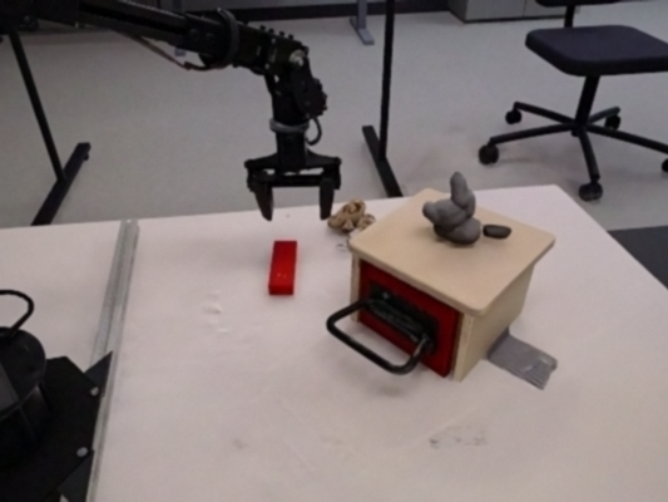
<question>Let me know the depth of the wooden cabinet at x=473, y=284. (in centimeters) Roughly is fine.</question>
<answer>around 50 cm</answer>
<question>Determine whether the grey plush toy at x=453, y=218 is positioned at a distance of less than 40 cm from the camera. Yes or no?</question>
<answer>no</answer>
<question>Tell me how far into the scene the red block at x=282, y=272 sits, measured from the camera. (in centimeters) Roughly is fine.</question>
<answer>around 66 cm</answer>
<question>I need to know if the drawer at x=420, y=319 is closer than 30 cm to the camera. Yes or no?</question>
<answer>no</answer>
<question>Can you tell how far the surface at x=612, y=492 is from the camera in centimeters? Roughly is fine.</question>
<answer>around 45 cm</answer>
<question>Is the surface at x=621, y=432 nearer to the point the photo was taken from than the surface at x=331, y=242? Yes or no?</question>
<answer>yes</answer>
<question>Tell me if the surface at x=647, y=57 is nearer to the camera than 400 cm. Yes or no?</question>
<answer>yes</answer>
